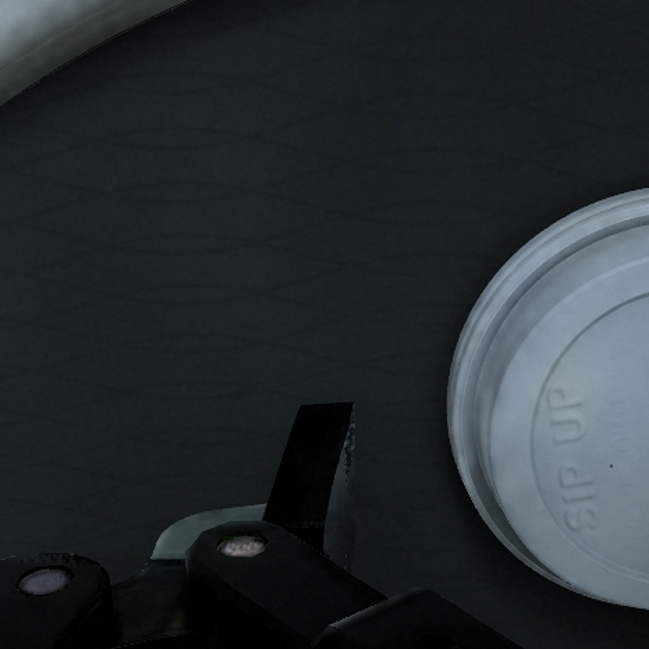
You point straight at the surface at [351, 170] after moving 4.7 centimetres left and 2.8 centimetres up.
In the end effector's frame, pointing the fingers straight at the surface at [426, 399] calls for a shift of 3.2 centimetres left and 1.9 centimetres down.
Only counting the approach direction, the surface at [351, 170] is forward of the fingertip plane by 5.6 centimetres.
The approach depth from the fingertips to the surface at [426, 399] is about 5.6 centimetres.
